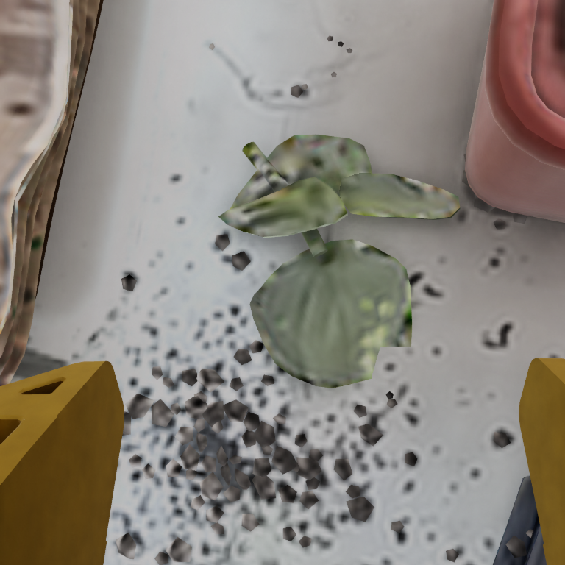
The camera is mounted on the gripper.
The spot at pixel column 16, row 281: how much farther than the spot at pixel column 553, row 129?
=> Roughly 4.9 cm.
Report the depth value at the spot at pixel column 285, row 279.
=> Roughly 17.1 cm.
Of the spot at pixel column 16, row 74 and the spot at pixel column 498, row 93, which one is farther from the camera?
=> The spot at pixel column 16, row 74.
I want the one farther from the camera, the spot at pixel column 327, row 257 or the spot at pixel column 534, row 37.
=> The spot at pixel column 327, row 257.
